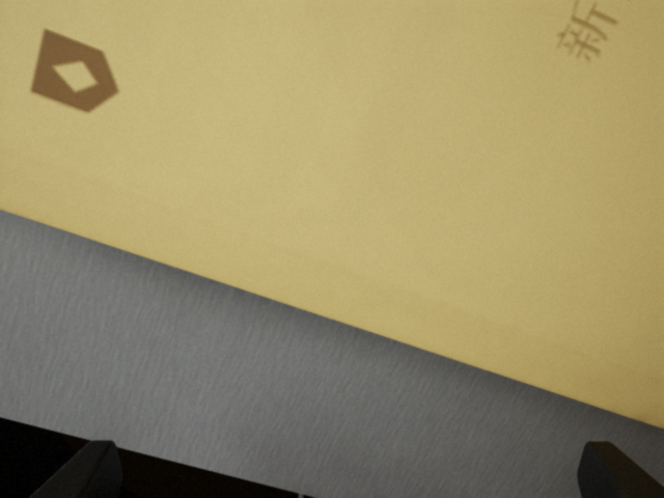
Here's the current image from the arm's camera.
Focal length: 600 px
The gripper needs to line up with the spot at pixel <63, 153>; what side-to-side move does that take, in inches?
left 1.9 in
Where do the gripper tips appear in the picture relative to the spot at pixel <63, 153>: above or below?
below
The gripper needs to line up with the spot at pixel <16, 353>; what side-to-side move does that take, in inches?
left 3.2 in
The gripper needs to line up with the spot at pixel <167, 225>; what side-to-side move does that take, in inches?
left 1.3 in
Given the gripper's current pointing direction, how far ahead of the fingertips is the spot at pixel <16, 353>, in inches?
~1.4 in
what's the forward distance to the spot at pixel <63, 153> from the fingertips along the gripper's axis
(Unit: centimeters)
~1.3 cm
